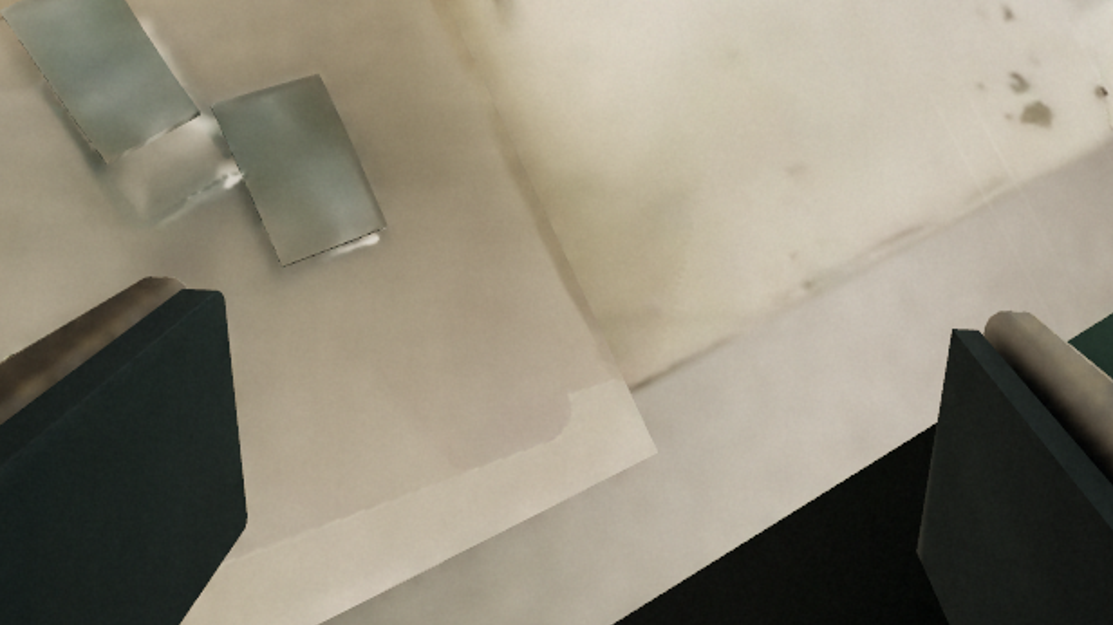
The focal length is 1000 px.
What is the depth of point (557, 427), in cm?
19.2
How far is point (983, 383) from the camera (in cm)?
7.0
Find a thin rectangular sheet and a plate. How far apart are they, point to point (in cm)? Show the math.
Thin rectangular sheet: at (447, 326), depth ≈ 18.9 cm
Plate: at (76, 22), depth ≈ 17.8 cm
Gap across the image ≈ 8.4 cm
Depth gap = 18.9 - 17.8 = 1.1 cm
Distance = sqrt(gap across the image^2 + depth gap^2) = sqrt(8.4^2 + 1.1^2) = 8.5 cm
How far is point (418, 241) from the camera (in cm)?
19.1
